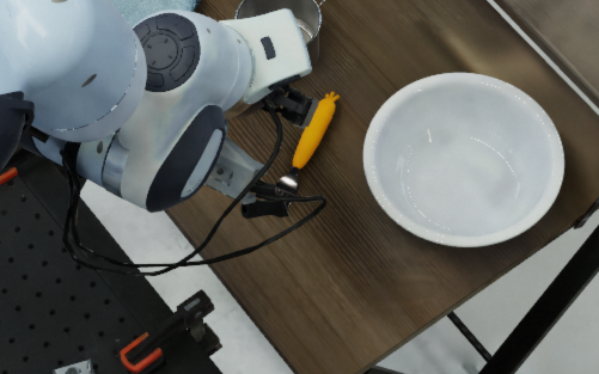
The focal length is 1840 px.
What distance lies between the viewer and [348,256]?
77.16 inches

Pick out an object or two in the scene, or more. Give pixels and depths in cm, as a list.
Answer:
- white basin (445, 170): 200.3 cm
- orange handled fork (288, 188): 199.8 cm

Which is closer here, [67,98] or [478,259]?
[67,98]

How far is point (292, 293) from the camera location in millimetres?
1940

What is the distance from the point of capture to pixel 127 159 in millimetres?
1593

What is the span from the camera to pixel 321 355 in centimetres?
190.6

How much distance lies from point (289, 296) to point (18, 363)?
0.293 meters

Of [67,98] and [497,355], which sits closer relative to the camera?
[67,98]

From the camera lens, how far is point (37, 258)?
6.272ft

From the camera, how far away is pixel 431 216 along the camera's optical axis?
1975mm

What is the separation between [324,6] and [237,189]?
1.486 ft

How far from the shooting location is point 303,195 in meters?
1.995

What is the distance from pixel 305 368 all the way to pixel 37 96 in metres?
0.672

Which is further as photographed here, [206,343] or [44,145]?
[206,343]

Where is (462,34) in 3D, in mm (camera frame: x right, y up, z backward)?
(184, 174, -2092)

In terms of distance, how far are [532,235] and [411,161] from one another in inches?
6.01

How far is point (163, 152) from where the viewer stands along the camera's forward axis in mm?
1588

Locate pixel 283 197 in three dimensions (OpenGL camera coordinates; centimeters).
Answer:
(-1.5, -1.0, -171.6)
